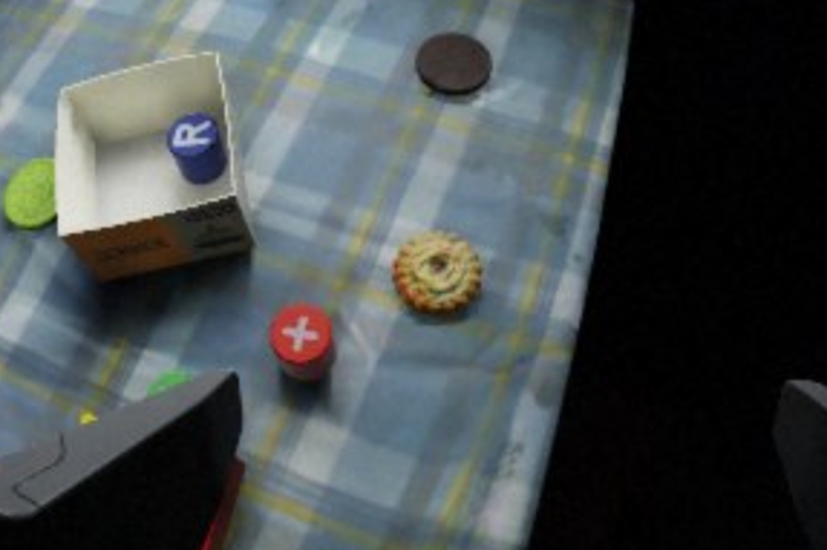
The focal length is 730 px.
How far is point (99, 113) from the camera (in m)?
0.36
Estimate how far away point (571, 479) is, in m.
1.04
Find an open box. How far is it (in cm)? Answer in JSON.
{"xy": [105, 168], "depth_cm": 38.0}
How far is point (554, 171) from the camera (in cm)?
39.1
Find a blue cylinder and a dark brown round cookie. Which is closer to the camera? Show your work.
Blue cylinder: at (194, 142), depth ≈ 35.5 cm
Dark brown round cookie: at (474, 64), depth ≈ 41.3 cm
Comparison: 35.5 < 41.3
Closer to the camera: blue cylinder
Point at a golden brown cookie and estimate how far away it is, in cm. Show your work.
Location: (425, 280)
Edges: (406, 242), (469, 304)
Size in the image = √((469 - 406)² + (304 - 242)²) = 88 px
Physical size ≈ 4.5 cm
Distance from the camera = focal length · physical size / size in the image = 730 · 4.5 / 88 = 37.3 cm
